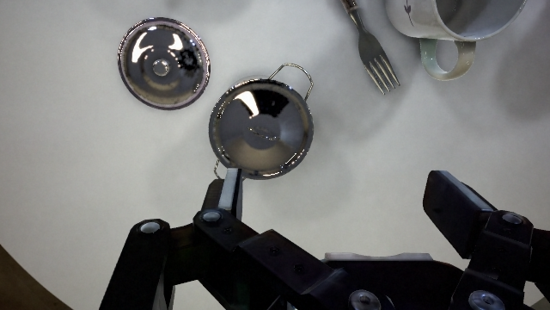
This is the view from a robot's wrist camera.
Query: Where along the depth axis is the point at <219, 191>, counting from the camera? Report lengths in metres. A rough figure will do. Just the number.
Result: 0.14
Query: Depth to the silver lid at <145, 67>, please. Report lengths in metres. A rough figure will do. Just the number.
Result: 0.35
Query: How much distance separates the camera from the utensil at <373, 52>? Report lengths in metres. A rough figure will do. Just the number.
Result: 0.37
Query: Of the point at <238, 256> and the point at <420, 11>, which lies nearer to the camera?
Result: point at <238, 256>
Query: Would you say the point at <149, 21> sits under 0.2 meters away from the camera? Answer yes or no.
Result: no
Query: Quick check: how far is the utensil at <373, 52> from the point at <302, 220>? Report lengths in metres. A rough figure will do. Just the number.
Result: 0.22
